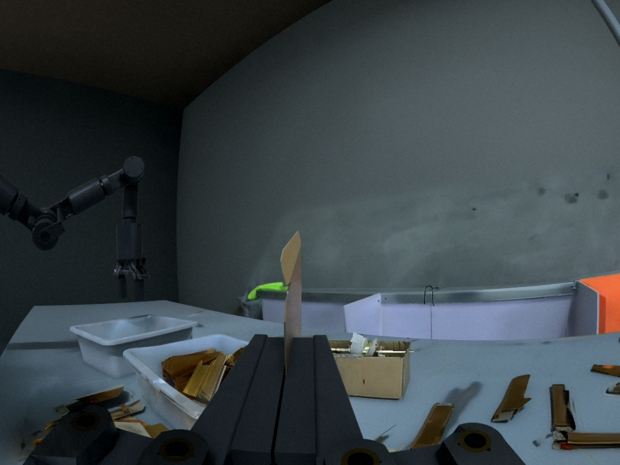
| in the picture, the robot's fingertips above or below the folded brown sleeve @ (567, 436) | above |
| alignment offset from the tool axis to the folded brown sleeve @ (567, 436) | right: 311 millimeters, then down: 200 millimeters |
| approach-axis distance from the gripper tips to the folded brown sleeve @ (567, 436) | 75 millimeters |
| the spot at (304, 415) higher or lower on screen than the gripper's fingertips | lower |
